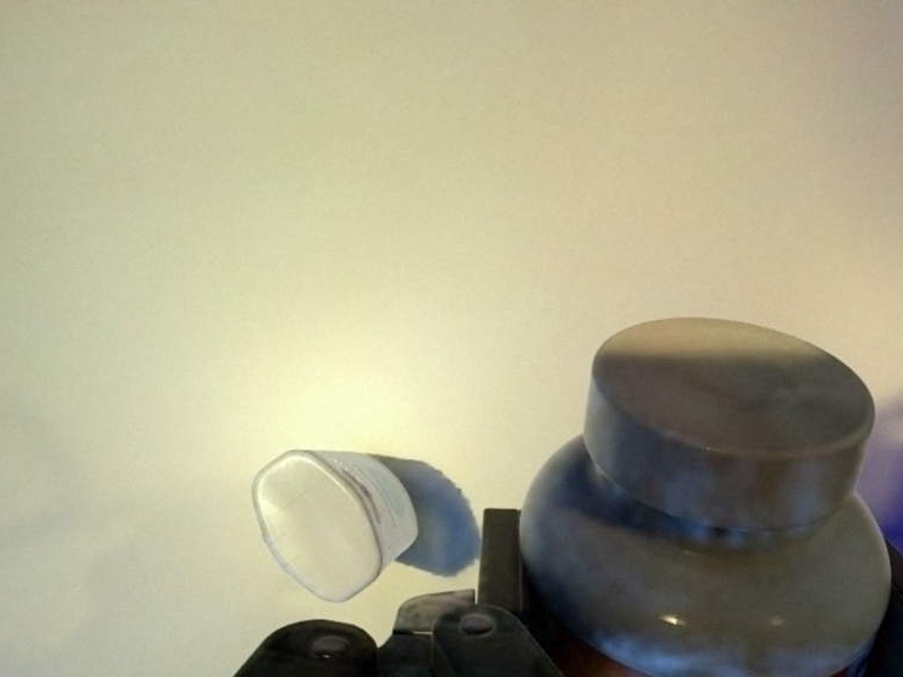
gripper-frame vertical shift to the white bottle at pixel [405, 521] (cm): down 6.7
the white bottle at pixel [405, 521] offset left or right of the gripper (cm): left 6.7
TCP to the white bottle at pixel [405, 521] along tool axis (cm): 16.7
